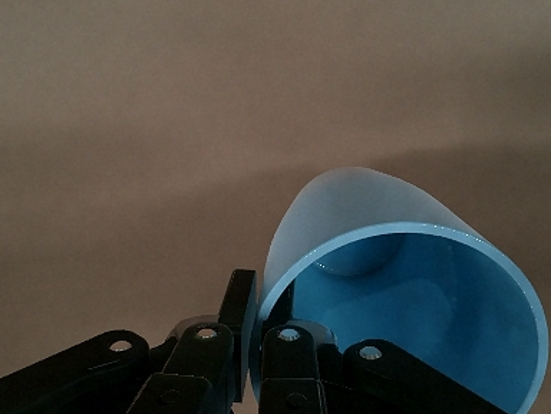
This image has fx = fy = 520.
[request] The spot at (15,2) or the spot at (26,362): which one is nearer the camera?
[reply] The spot at (15,2).
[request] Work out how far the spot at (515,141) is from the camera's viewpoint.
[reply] 266 mm.
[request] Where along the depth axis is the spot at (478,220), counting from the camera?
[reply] 278 mm.
